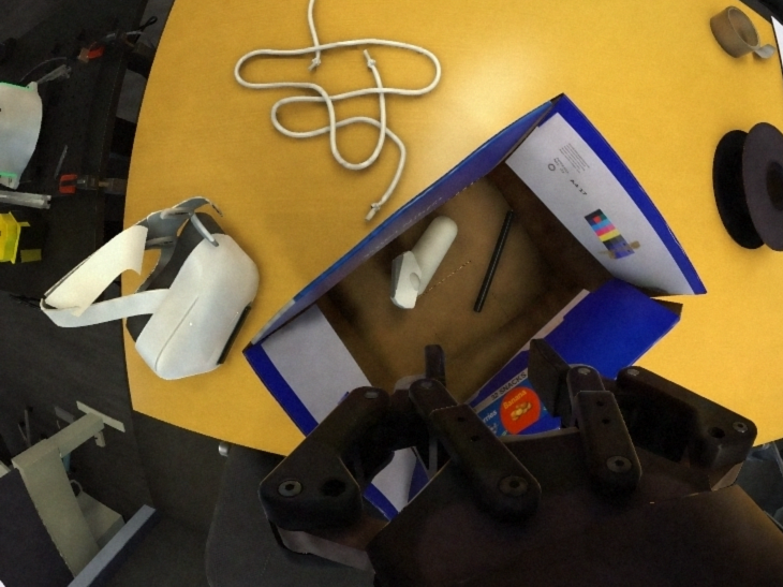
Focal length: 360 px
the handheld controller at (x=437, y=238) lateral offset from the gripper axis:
Left by 10 mm
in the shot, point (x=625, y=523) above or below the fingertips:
Below
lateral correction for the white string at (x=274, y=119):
Left by 202 mm
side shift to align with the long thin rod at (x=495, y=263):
Right by 57 mm
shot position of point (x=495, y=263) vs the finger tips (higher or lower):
Higher
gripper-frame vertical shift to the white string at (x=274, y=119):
Up by 180 mm
